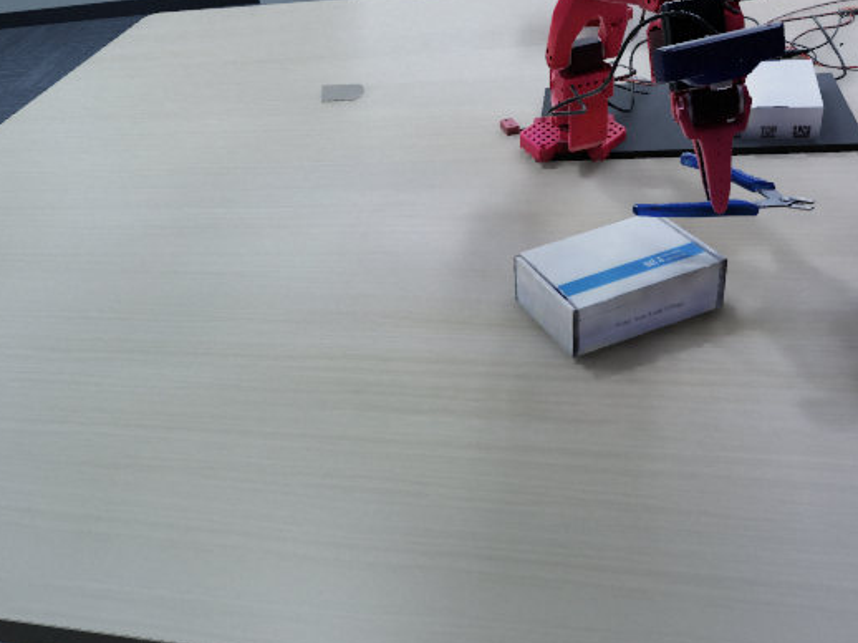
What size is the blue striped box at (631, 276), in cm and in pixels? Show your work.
Real span ≈ 14.8 cm
Edge pixels: (528, 311), (712, 250)
Apparent span = √((712 - 528)² + (311 - 250)²) = 194 px
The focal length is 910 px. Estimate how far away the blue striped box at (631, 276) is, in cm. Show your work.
Depth = focal length · real span / apparent span = 910 · 14.8 / 194 = 69.4 cm
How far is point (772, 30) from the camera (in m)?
0.593
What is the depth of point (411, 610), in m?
0.521
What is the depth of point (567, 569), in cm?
53.0
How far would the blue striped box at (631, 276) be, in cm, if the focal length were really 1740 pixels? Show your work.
Depth = focal length · real span / apparent span = 1740 · 14.8 / 194 = 132.7 cm
